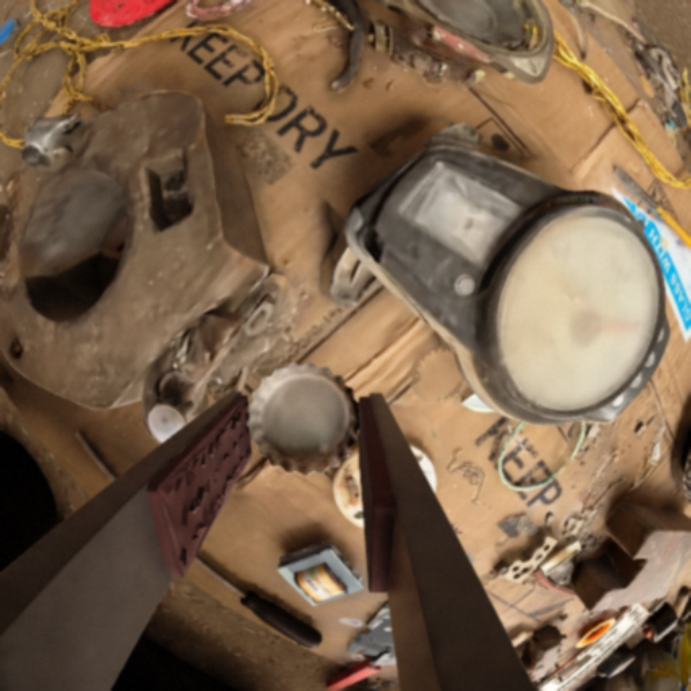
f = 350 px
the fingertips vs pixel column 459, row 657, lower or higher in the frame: higher
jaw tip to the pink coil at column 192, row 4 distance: 0.277 m
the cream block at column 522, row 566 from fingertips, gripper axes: right 0.166 m, down 0.186 m, forward 0.114 m
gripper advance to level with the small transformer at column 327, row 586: 0.085 m
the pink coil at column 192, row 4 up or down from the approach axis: up
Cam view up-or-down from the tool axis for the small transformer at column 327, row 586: down
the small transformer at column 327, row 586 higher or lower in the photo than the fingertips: lower
